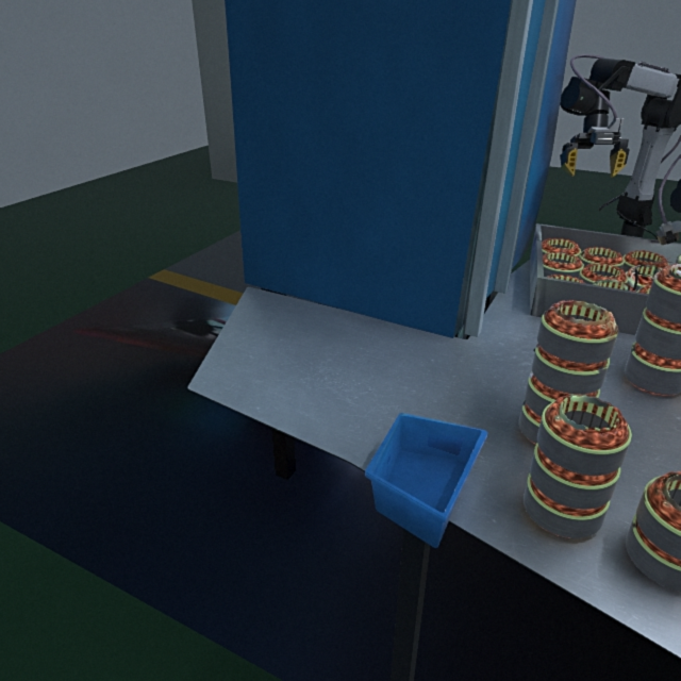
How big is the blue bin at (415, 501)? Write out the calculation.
Real size ≈ 13.6 cm
Edge pixels: (376, 452), (461, 489)
Apparent size = sqrt((461 - 376)^2 + (489 - 452)^2) = 93 px
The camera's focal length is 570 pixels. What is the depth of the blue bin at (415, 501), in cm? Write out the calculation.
Depth = focal length * real size / apparent size = 570 * 13.6 / 93 = 83.4 cm
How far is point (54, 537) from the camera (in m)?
1.665
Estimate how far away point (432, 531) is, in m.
0.774
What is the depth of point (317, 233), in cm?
133.3
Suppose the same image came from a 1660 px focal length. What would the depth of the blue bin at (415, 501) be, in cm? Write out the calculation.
Depth = focal length * real size / apparent size = 1660 * 13.6 / 93 = 242.8 cm
